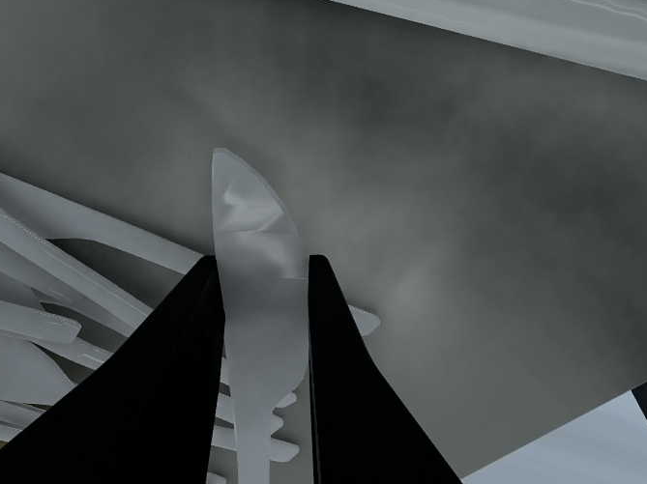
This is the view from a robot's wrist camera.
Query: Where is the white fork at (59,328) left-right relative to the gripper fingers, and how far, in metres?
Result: Left: 0.060 m.
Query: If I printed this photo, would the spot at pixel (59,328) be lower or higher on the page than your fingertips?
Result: Lower.
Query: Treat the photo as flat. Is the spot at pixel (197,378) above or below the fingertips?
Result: Below.
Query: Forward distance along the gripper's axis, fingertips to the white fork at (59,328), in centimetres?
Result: About 1.4 cm.
